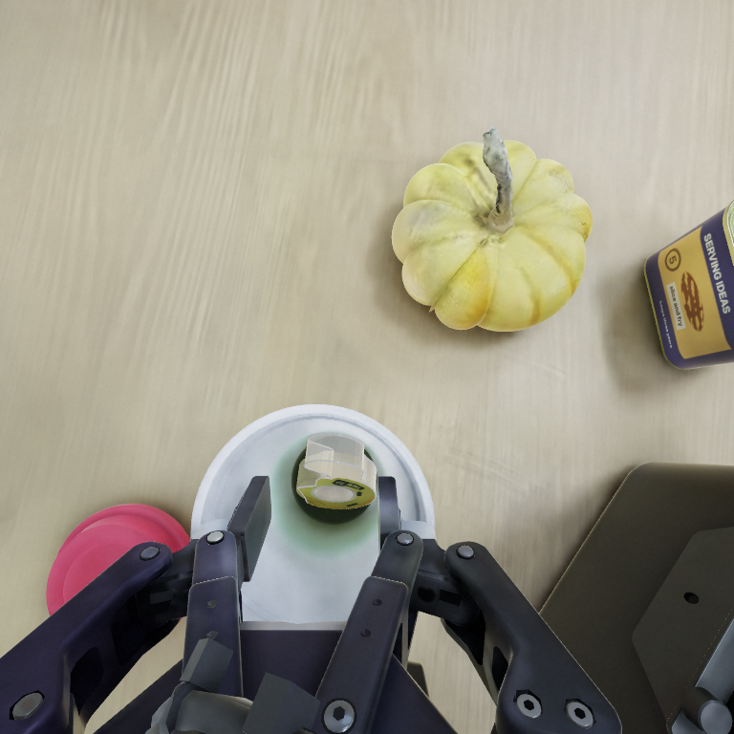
[request] How much farther from the viewer is point (293,532) than point (344,676)?
[reply] about 16.8cm
[request] How far does the yellow pumpkin located at (469,243) lie from the point of view of this shot?
[reply] about 28.1cm
[request] is point (642,716) further away than 10cm from cam
Yes or no?
[reply] yes
[request] What is the depth separation between point (140,701) and point (554,283), the farther of the two?
[reply] about 18.7cm
[request] The small tape dispenser located at (343,474) — depth?
[reply] about 25.4cm
[request] What's the distance from my viewpoint to point (491,302)?
[reply] about 28.2cm
[request] Compute the depth of point (443,215) in camera coordinates.
[reply] about 28.1cm
[request] Taking depth into account, what's the distance between the small tape dispenser located at (343,474) and point (491,302)?
[reply] about 14.6cm
